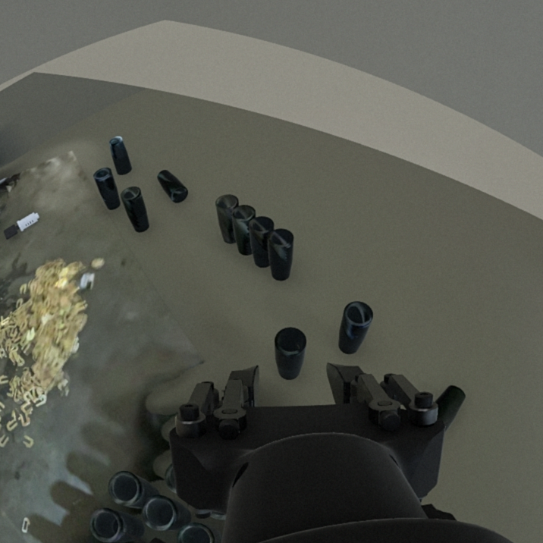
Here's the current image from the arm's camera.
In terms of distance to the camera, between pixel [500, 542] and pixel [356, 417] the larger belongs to pixel [356, 417].
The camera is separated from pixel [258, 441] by 10.9 cm.
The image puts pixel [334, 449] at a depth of 7.9 cm.
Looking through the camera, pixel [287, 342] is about 29.5 cm away.
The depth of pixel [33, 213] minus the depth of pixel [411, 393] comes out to 31.4 cm.
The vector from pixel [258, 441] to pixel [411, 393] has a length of 5.8 cm.
